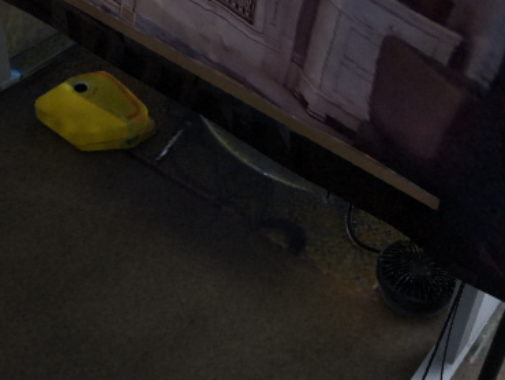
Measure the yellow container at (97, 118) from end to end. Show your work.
Real span ≈ 21.3 cm
Endpoints: (61, 136), (132, 94)
Span in the image = √((132 - 61)² + (136 - 94)²) = 82 px
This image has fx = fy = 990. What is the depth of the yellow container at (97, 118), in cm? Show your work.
Distance from the camera = focal length × real span / span in the image = 990 × 21.3 / 82 = 257.2 cm
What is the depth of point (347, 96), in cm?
141.2
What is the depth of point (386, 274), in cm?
235.0
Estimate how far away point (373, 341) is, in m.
2.29
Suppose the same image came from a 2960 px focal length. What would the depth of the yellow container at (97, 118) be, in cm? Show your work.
Distance from the camera = focal length × real span / span in the image = 2960 × 21.3 / 82 = 768.9 cm
